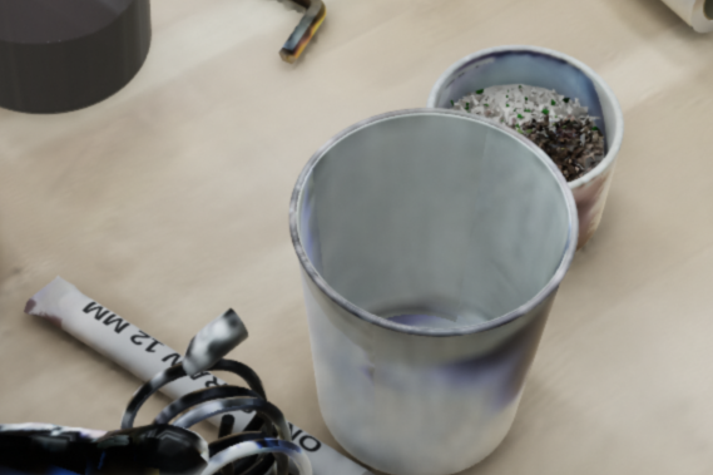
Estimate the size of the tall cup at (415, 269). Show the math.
Real size ≈ 13.7 cm
Opposite edges: (348, 452), (473, 114)
Size in pixels = √((473 - 348)² + (452 - 114)²) = 360 px
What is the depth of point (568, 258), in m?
0.643
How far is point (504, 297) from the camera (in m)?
0.731
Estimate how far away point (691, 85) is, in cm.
85.0
